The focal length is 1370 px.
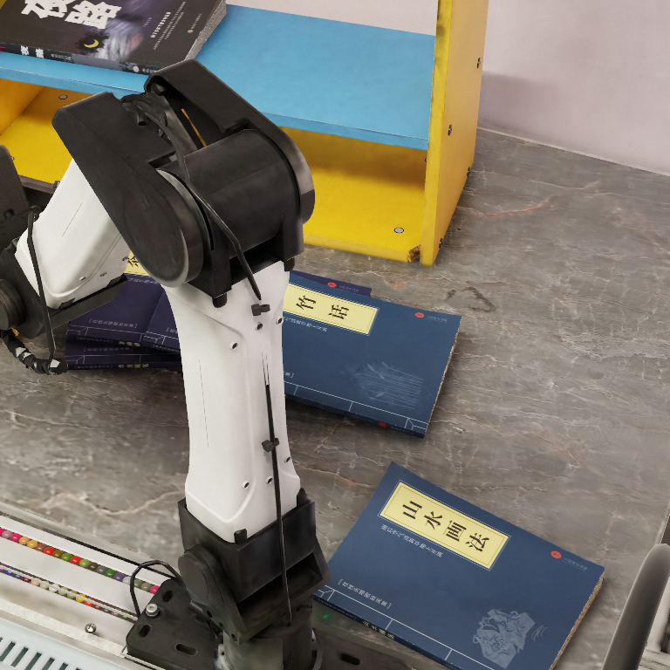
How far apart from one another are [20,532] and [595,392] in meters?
0.508

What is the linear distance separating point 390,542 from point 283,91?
484 millimetres

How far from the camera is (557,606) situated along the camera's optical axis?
100.5 centimetres

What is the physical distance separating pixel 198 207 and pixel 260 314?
0.084 m

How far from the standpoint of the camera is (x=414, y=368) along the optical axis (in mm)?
1190

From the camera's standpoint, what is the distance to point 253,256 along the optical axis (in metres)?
0.781

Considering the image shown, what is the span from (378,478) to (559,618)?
200 millimetres

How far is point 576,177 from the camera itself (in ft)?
4.832

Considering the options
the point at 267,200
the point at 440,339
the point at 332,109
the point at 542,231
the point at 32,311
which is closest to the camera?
the point at 267,200

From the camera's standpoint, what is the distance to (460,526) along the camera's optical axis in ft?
3.453

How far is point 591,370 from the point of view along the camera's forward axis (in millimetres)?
1232

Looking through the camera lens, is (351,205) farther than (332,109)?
Yes

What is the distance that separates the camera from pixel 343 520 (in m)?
1.087

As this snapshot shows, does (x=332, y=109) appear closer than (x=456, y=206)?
Yes

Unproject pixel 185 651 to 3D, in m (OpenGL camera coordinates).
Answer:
(-0.108, -0.228, -0.983)

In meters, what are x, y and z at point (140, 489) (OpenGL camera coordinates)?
(-0.158, -0.125, -1.106)

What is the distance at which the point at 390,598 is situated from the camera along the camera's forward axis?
1.013 metres
